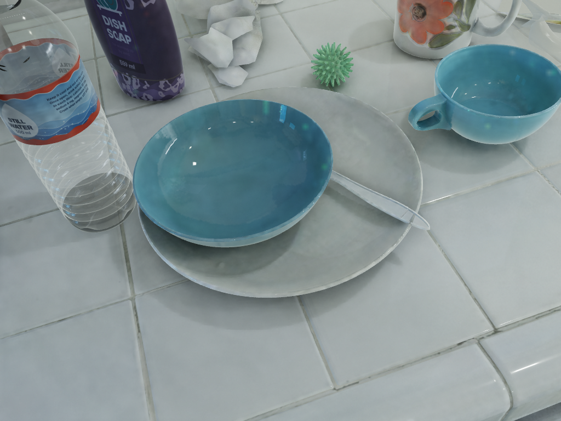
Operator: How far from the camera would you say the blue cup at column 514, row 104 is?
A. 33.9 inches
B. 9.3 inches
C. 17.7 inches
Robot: C. 17.7 inches
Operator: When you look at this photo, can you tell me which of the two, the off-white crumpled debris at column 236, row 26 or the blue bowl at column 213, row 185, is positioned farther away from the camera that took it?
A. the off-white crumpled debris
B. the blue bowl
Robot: A. the off-white crumpled debris
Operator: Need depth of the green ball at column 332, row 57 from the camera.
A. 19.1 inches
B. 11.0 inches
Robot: A. 19.1 inches
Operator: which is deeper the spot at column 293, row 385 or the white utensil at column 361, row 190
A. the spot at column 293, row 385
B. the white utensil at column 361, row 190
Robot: B. the white utensil at column 361, row 190
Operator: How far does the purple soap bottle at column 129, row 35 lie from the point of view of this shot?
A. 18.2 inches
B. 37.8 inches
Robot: A. 18.2 inches
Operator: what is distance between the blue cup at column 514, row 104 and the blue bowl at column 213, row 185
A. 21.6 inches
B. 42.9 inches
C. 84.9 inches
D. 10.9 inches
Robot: D. 10.9 inches
